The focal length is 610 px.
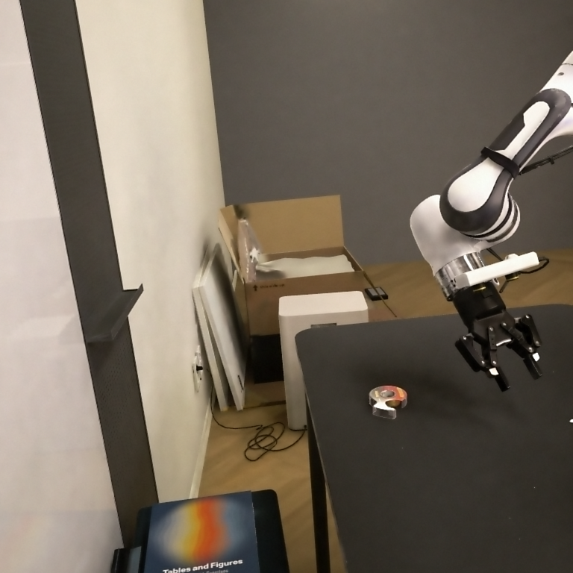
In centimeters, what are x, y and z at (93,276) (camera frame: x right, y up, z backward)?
(-38.0, 2.0, -120.8)

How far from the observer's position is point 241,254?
276.0 centimetres

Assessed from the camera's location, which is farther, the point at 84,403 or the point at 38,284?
the point at 84,403

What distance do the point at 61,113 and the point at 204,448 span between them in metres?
1.548

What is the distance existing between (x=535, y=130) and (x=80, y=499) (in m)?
0.949

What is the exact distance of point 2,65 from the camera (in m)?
0.871

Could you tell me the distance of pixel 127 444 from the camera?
1.347 m

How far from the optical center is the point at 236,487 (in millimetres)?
2142

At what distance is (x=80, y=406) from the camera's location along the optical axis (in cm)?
107.4

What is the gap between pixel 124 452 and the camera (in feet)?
4.324

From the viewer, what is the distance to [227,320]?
9.294 ft

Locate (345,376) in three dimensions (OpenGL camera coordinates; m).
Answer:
(0.118, -0.180, -1.224)

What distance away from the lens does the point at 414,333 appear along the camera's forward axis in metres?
1.404

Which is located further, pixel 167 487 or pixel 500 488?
pixel 167 487

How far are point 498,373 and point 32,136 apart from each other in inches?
32.52

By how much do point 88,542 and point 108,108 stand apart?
0.938 meters

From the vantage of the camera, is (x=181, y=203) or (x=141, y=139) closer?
(x=141, y=139)
